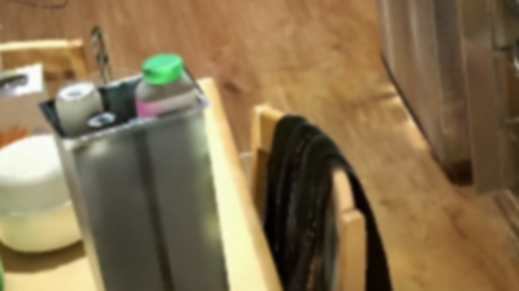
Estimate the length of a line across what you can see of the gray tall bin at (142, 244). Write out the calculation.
Real span ≈ 21.4 cm
Edges: (78, 219), (213, 178)
Apparent span = √((213 − 78)² + (219 − 178)²) = 141 px
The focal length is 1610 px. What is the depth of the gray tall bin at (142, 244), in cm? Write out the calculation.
Distance from the camera = focal length × real span / apparent span = 1610 × 21.4 / 141 = 244.4 cm
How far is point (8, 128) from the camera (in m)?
3.04
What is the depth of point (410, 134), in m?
4.50
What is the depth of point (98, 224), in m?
2.37
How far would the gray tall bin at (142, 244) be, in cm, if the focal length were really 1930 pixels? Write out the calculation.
Distance from the camera = focal length × real span / apparent span = 1930 × 21.4 / 141 = 292.9 cm
